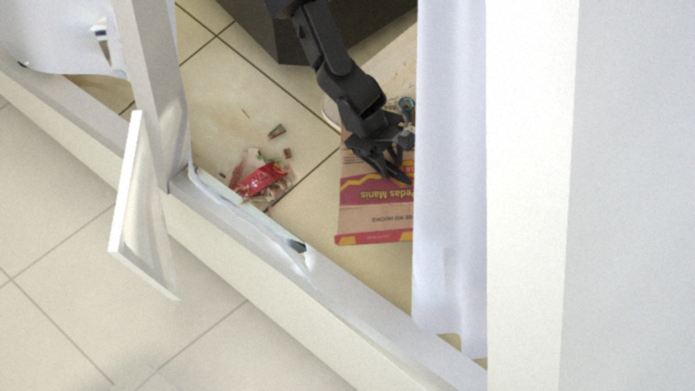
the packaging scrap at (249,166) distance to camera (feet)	13.1
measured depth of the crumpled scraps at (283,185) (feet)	13.0
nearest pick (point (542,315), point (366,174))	point (542,315)
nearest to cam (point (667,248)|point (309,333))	point (667,248)
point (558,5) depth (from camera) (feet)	7.7
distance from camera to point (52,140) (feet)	14.3
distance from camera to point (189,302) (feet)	13.4
